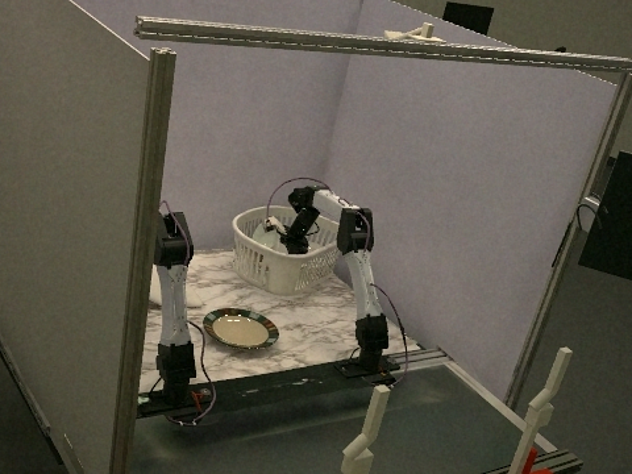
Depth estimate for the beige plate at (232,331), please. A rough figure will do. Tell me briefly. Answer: About 247 centimetres.
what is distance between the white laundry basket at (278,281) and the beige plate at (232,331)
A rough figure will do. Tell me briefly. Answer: roughly 31 centimetres
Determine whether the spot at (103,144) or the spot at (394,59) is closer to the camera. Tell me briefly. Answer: The spot at (103,144) is nearer the lens.
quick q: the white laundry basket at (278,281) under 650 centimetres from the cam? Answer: Yes.
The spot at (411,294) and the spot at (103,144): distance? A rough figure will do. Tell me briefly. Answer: roughly 144 centimetres
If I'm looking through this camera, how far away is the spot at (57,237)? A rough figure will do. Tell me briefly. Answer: It's about 184 centimetres away.
